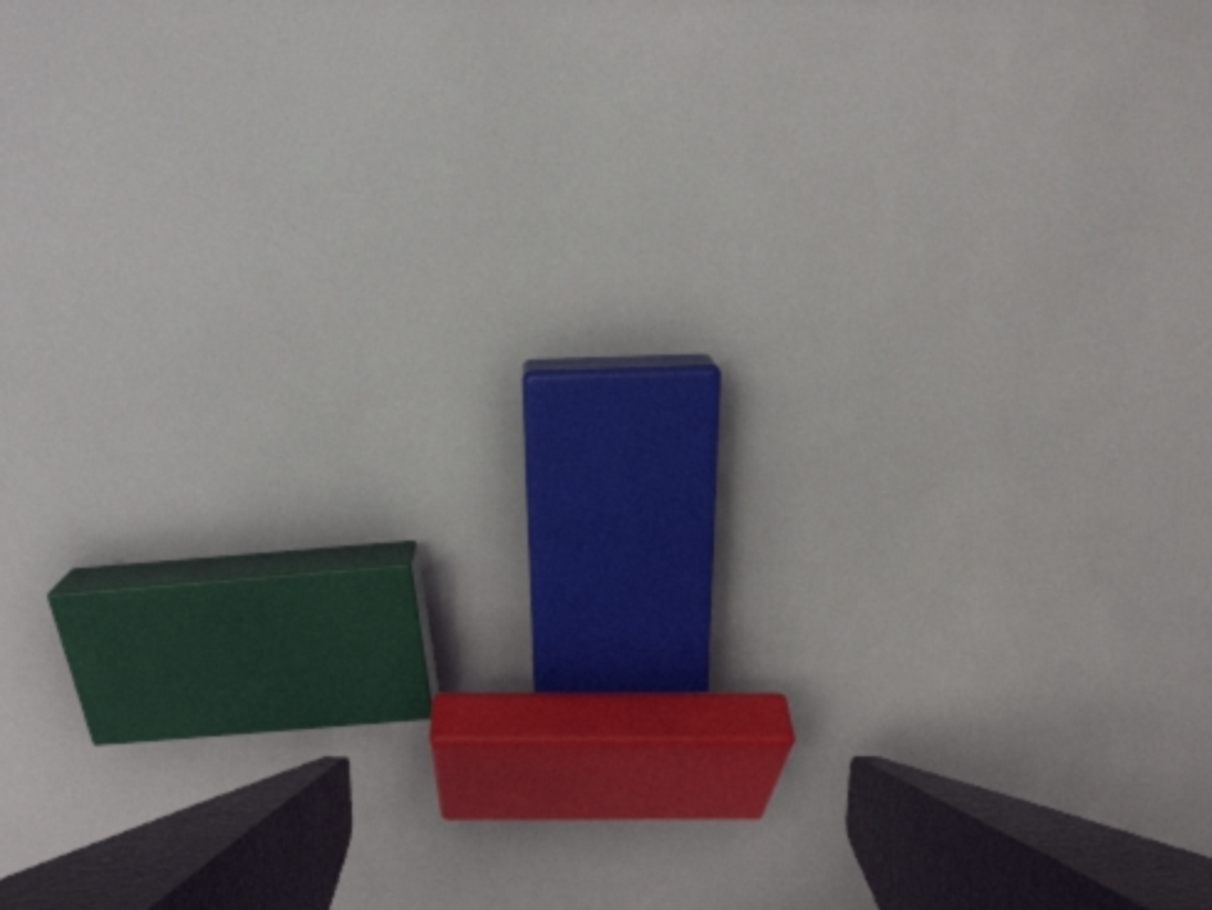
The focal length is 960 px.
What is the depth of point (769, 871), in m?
0.14
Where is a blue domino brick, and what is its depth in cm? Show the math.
Location: (640, 544)
Endpoints: (528, 523), (716, 523)
Apparent span = 716 - 528 = 188 px
Actual span ≈ 2.1 cm
Distance = focal length * actual span / apparent span = 960 * 2.1 / 188 = 10.7 cm
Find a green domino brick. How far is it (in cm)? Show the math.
Location: (234, 673)
Endpoints: (67, 658), (428, 629)
Apparent span = sqrt((428 - 67)^2 + (658 - 629)^2) = 362 px
Actual span ≈ 4.3 cm
Distance = focal length * actual span / apparent span = 960 * 4.3 / 362 = 11.4 cm
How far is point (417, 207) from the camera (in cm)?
10.2
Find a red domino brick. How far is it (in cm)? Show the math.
Location: (633, 750)
Endpoints: (431, 756), (790, 756)
Apparent span = 790 - 431 = 359 px
Actual span ≈ 4.2 cm
Distance = focal length * actual span / apparent span = 960 * 4.2 / 359 = 11.2 cm
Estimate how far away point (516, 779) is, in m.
0.12
